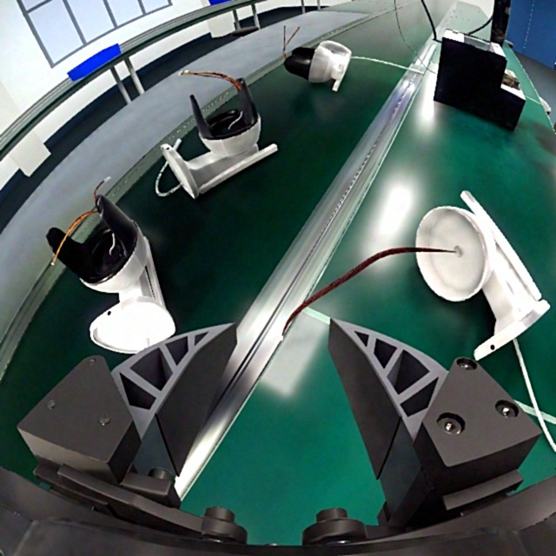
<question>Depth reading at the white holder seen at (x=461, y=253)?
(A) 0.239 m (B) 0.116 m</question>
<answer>A</answer>
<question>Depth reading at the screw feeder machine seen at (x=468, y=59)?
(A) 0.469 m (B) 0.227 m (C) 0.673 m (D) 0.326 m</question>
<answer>D</answer>
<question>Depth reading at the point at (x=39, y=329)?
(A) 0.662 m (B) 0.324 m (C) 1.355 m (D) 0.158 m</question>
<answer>B</answer>
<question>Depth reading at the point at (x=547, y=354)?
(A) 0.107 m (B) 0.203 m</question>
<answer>B</answer>
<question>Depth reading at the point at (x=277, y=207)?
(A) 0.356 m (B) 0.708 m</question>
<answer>A</answer>
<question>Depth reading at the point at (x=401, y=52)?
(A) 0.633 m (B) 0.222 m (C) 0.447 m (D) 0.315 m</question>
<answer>A</answer>
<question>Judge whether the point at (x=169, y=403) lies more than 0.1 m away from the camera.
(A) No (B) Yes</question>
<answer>A</answer>
